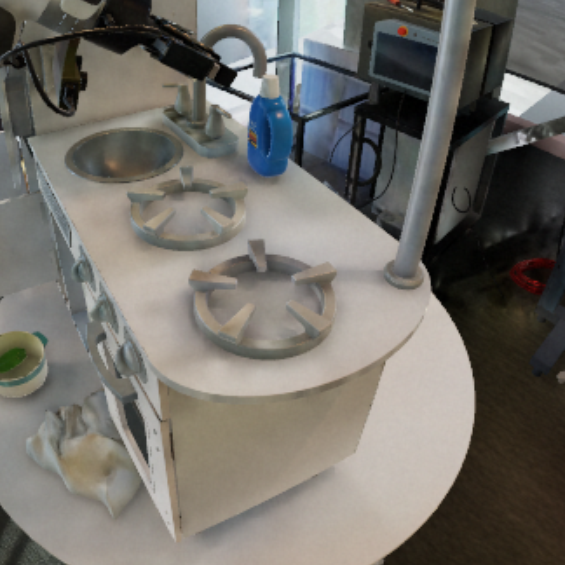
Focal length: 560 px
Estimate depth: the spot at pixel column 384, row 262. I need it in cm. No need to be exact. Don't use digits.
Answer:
fifty-eight centimetres
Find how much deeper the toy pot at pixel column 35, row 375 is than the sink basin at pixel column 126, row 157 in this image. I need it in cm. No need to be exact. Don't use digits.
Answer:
thirteen centimetres
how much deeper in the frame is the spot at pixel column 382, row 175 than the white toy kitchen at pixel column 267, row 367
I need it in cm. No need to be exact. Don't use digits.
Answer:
one hundred ninety-five centimetres
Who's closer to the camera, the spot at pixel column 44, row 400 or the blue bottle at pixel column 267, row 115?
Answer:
the blue bottle at pixel column 267, row 115
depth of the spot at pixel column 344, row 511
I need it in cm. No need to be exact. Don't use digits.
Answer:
eighty-three centimetres
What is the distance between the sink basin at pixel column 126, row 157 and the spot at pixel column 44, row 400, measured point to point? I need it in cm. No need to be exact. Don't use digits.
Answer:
forty-seven centimetres
